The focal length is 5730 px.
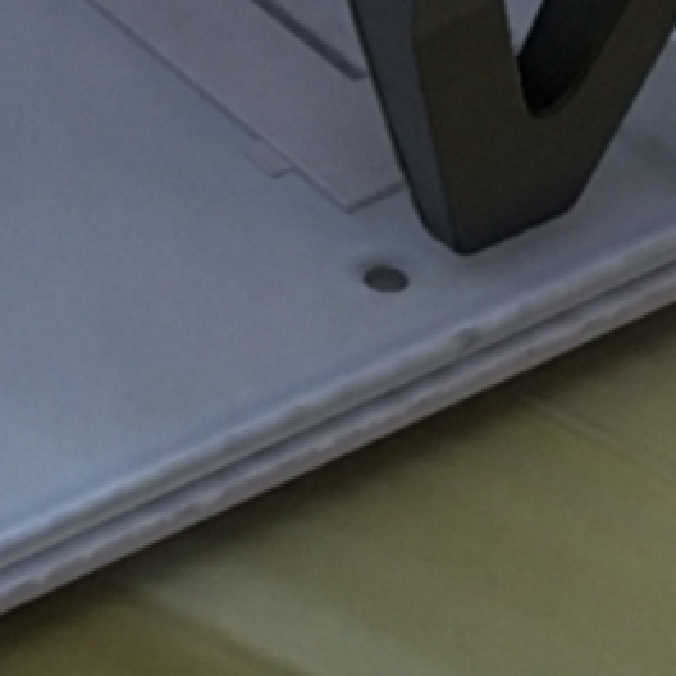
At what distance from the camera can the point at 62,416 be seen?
1.564 feet

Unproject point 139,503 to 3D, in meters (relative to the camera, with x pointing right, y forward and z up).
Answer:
(-0.016, 0.473, -0.014)

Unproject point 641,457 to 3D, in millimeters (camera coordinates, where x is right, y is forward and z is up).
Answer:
(26, 496, -10)

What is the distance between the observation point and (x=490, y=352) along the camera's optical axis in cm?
49.3

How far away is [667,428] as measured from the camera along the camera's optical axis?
50.0 centimetres

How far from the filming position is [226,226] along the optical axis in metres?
0.498

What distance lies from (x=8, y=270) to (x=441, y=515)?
4.3 cm

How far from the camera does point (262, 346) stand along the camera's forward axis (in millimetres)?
486

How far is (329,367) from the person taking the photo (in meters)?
0.485

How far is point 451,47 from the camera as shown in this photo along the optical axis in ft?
1.545

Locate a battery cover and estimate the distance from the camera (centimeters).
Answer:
[277, 52], 51.6 centimeters

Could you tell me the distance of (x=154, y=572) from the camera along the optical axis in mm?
480
